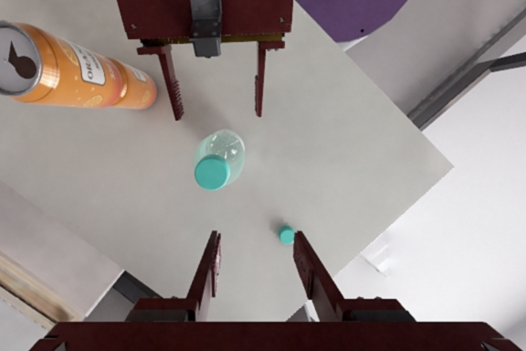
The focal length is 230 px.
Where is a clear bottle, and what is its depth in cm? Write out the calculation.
Position in the image: (231, 148)
Opposite edges: (199, 142), (243, 165)
Apparent size = sqrt((243 - 199)**2 + (165 - 142)**2) = 50 px
Physical size ~ 5.7 cm
Distance = focal length * physical size / apparent size = 230 * 5.7 / 50 = 26.2 cm
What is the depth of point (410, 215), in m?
1.29
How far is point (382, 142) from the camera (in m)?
0.43
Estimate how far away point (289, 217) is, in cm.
45.8
